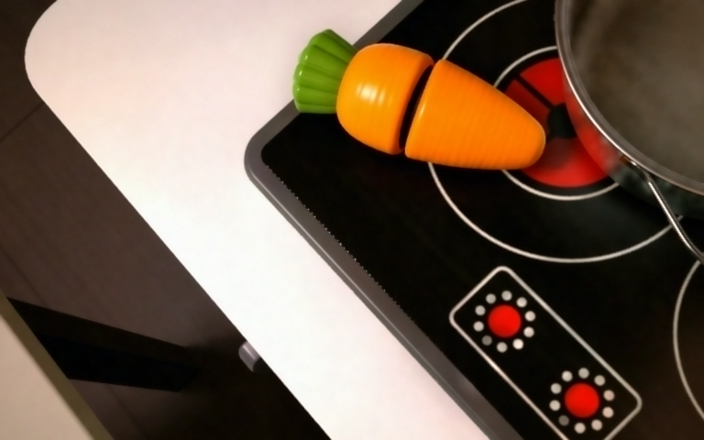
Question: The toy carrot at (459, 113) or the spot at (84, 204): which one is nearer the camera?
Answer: the toy carrot at (459, 113)

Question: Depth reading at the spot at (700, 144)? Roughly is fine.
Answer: approximately 29 cm

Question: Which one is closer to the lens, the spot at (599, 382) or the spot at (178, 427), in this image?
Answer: the spot at (599, 382)

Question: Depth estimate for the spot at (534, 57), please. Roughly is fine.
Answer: approximately 31 cm

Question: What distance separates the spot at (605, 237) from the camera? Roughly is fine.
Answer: approximately 28 cm

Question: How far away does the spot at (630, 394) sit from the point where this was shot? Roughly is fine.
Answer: approximately 27 cm

